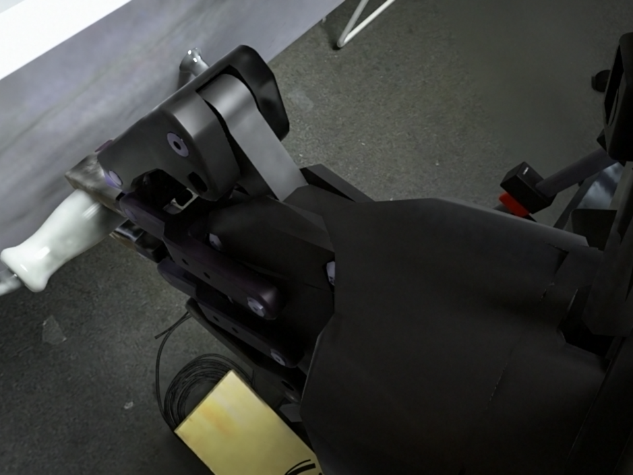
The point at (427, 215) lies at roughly 0.105 m from the camera.
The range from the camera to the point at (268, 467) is 0.827 m.
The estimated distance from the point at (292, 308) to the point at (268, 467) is 0.794 m.
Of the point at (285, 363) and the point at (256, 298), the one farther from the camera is the point at (285, 363).
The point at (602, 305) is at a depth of 0.074 m.
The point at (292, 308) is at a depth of 0.127 m.
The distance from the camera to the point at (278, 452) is 0.840 m.
